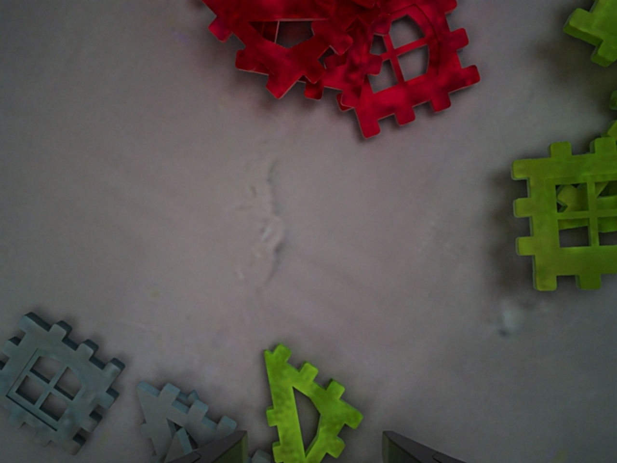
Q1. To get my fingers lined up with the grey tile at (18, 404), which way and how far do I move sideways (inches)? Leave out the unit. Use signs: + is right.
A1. -5.2

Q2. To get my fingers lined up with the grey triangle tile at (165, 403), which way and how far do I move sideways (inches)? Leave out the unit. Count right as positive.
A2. -2.5

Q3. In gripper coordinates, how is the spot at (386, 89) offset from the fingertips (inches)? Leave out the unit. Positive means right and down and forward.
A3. 1.1, -5.3, 0.7

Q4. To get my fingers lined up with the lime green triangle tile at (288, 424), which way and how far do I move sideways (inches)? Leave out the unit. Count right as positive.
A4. -0.4

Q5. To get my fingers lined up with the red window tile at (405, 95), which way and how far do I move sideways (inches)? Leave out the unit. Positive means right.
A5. 1.4

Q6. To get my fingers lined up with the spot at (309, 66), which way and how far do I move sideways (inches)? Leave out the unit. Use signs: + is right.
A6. -0.1

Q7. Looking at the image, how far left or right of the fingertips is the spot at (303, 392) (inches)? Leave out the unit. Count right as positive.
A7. -0.2

